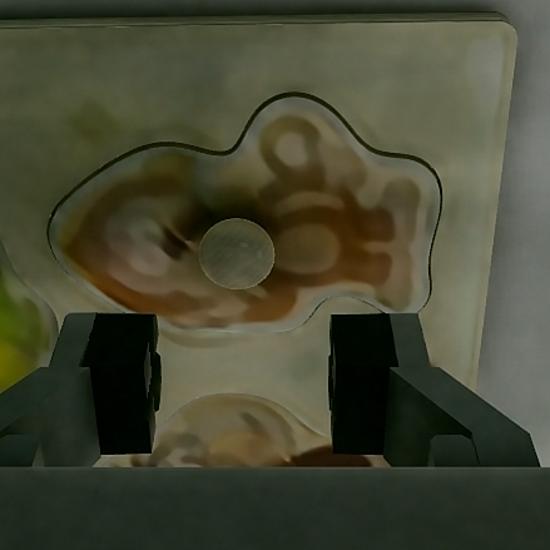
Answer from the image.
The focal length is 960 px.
Operator: Distance of pixel 227,470 from the lens?
Robot: 0.114 m.
Operator: Tell me how far it is between pixel 296,501 and pixel 26,233.
Robot: 0.090 m.
Operator: What's the z-distance of pixel 26,233 from the camera?
Robot: 0.177 m.
Operator: How far is pixel 275,53 to pixel 227,470?
Robot: 0.074 m.
Operator: how much further is pixel 275,53 than pixel 296,501 from the cam
Robot: 0.049 m.
